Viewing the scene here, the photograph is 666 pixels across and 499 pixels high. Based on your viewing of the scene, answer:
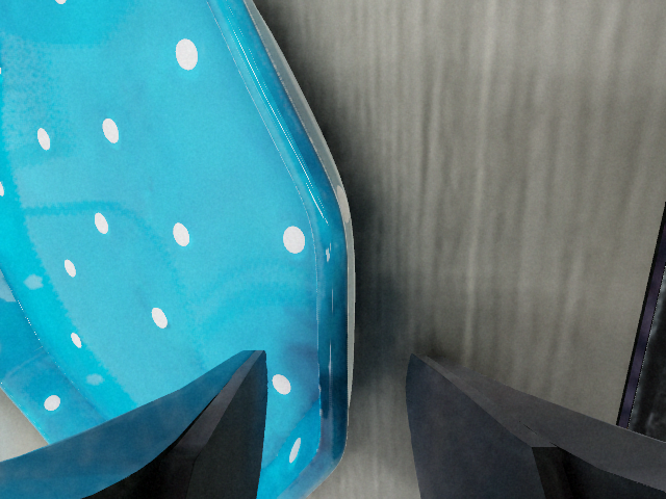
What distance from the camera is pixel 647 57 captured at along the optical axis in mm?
72

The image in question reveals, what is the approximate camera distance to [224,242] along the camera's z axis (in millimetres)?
125

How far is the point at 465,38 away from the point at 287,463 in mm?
103

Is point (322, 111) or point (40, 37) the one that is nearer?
point (322, 111)

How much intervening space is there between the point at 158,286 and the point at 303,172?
86mm

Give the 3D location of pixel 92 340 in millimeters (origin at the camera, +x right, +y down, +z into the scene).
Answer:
(-90, 34, 184)

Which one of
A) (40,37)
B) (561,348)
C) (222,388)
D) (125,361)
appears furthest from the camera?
(125,361)

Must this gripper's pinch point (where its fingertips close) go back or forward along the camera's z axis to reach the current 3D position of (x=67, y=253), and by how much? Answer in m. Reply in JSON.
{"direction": "forward", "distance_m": 0.068}

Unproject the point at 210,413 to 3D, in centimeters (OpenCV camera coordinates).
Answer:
(-1.5, 2.0, 6.1)

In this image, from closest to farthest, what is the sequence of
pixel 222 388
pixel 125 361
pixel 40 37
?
pixel 222 388
pixel 40 37
pixel 125 361

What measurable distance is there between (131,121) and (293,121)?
6.9 centimetres

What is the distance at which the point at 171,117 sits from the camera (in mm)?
121

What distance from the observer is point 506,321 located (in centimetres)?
9.8

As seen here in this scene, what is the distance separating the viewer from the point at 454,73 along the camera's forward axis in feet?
0.289

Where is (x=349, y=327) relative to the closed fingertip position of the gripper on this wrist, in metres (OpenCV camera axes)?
(0.000, -0.005, -0.007)

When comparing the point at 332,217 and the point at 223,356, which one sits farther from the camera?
the point at 223,356

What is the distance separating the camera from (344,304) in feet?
0.288

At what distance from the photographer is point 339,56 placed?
0.099m

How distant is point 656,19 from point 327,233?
57 millimetres

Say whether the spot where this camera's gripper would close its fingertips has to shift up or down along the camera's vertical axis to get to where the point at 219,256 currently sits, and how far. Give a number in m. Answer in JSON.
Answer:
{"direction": "up", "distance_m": 0.019}

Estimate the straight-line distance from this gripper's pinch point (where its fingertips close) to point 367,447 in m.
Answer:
0.043

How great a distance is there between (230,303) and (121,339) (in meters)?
0.063

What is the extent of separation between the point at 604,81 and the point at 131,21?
104 mm

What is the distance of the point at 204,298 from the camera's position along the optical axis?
13.8cm

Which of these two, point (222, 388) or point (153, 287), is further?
point (153, 287)

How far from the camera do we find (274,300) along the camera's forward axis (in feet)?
0.401

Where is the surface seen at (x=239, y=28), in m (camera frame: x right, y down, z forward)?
(-0.015, -0.036, 0.080)
